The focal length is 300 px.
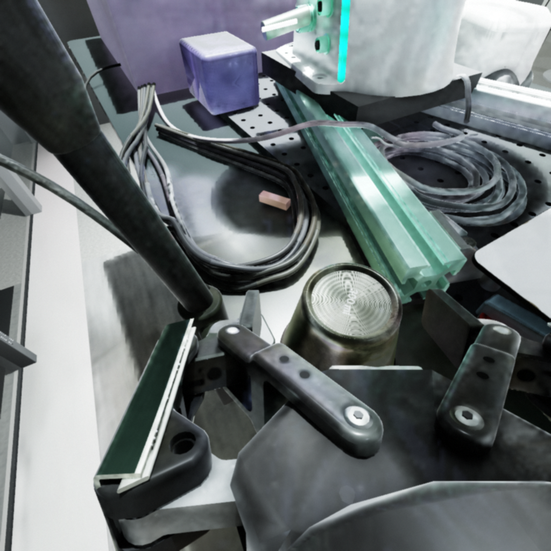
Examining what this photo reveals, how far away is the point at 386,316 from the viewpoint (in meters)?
0.141

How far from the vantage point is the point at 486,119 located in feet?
1.138

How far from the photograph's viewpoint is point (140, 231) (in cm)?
10.8

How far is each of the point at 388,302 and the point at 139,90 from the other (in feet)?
1.528

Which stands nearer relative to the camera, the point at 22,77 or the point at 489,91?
the point at 22,77

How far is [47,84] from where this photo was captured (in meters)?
0.071

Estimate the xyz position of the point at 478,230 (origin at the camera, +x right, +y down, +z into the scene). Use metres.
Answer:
(0.168, -0.037, 0.249)

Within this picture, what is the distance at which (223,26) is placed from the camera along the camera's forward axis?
1.412ft

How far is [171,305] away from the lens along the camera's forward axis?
1.147 metres

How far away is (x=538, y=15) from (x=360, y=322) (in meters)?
0.464

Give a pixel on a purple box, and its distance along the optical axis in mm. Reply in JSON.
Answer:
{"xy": [231, 65], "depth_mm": 366}

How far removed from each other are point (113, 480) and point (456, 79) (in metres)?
0.422

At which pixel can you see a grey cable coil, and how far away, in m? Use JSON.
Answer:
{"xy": [470, 158], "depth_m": 0.299}

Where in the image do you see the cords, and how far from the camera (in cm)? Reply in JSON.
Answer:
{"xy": [207, 148], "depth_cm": 34.8}

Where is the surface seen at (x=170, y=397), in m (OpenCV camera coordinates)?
(-0.028, 0.033, 0.080)

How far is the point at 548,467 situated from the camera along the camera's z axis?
0.214 ft

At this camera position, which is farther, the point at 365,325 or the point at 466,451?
the point at 365,325

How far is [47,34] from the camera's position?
0.226 feet

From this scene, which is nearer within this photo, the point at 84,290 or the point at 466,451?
the point at 466,451

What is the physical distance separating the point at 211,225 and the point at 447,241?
0.625 ft
